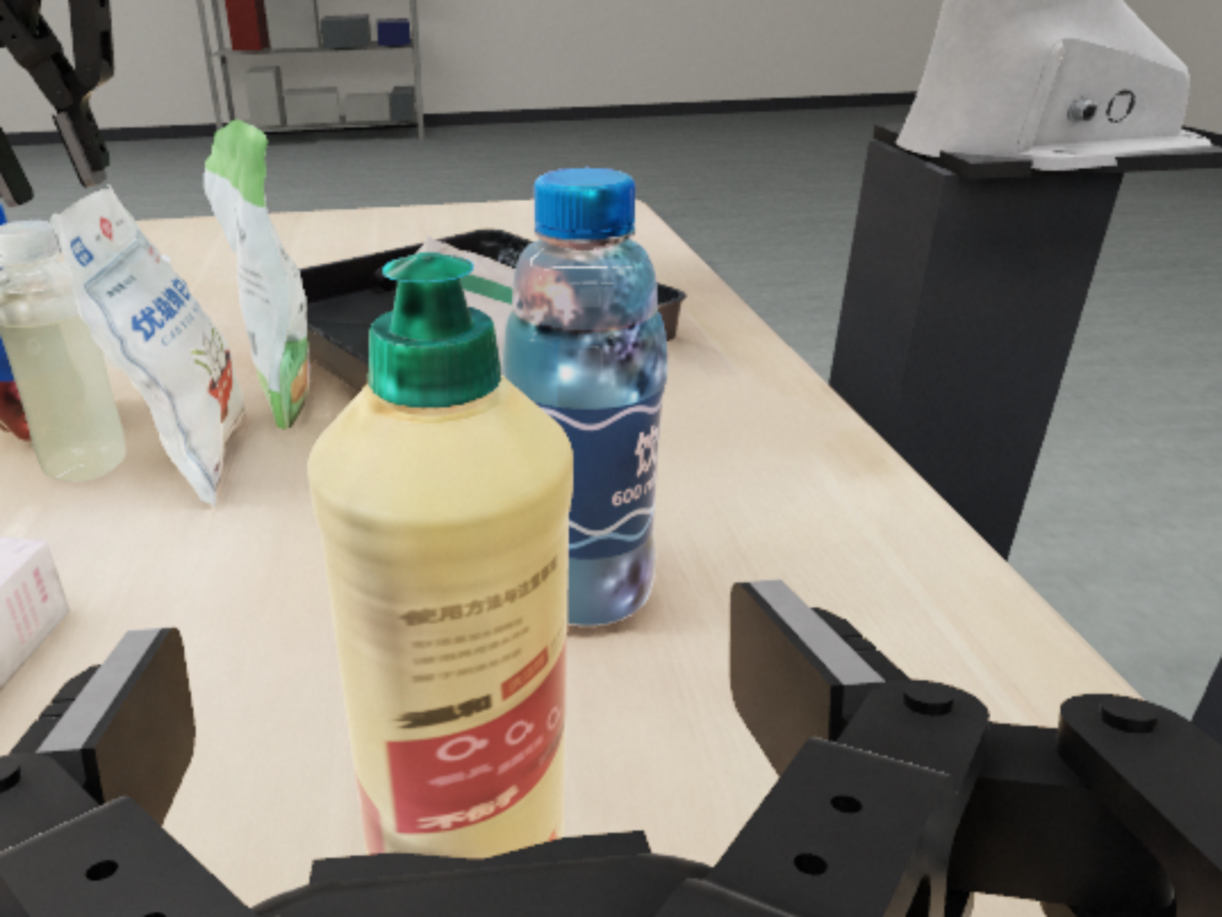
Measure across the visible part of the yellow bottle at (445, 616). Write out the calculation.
True span ≈ 5.5 cm
Edge pixels: (332, 616), (566, 616)
Apparent span = 566 - 332 = 234 px
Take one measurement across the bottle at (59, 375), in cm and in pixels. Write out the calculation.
True span ≈ 13.5 cm
Edge pixels: (22, 264), (94, 477)
Apparent span = √((94 - 22)² + (477 - 264)²) = 225 px
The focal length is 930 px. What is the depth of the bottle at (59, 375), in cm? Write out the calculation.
Depth = focal length · true span / apparent span = 930 · 13.5 / 225 = 55.8 cm
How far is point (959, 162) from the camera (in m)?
0.702
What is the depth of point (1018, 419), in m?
0.812
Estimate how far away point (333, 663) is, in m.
0.432
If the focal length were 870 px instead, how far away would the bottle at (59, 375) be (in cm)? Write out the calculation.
Depth = focal length · true span / apparent span = 870 · 13.5 / 225 = 52.2 cm
